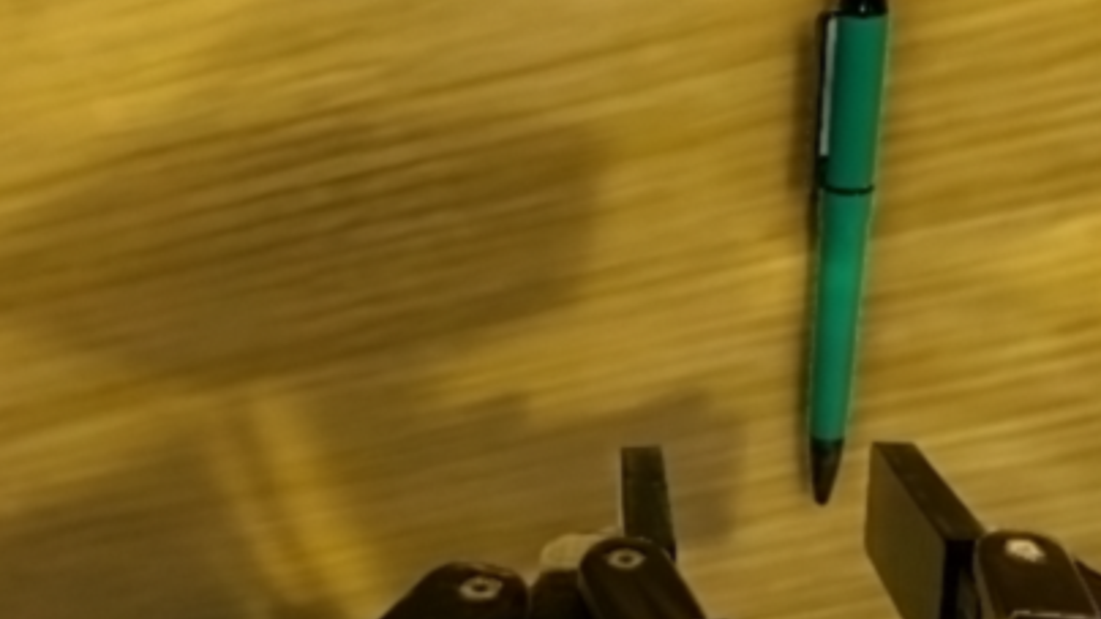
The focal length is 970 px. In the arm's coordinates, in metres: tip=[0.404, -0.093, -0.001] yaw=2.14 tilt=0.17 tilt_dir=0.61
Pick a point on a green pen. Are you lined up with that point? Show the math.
Green pen: pixel (848, 189)
Spot straight below the gripper: (711, 323)
Error right in the picture ≈ 0.027 m
Error up in the picture ≈ 0.036 m
Picture right, in the arm's axes = (cos(yaw), sin(yaw)) = (cos(2.14), sin(2.14)) = (-0.539, 0.842)
Picture up, in the arm's axes = (-sin(yaw), cos(yaw)) = (-0.842, -0.539)
Move = error right × picture right + error up × picture up = 0.027 × (-0.539, 0.842) + 0.036 × (-0.842, -0.539) = (-0.045, 0.003) m
New position = tip + move = (0.404, -0.093) + (-0.045, 0.003) = (0.359, -0.090) m
Length of the move = √((-0.045)² + 0.003²) = 0.045 m
Lined up (within 0.02 m)? 0.045 ≥ 0.02, so no
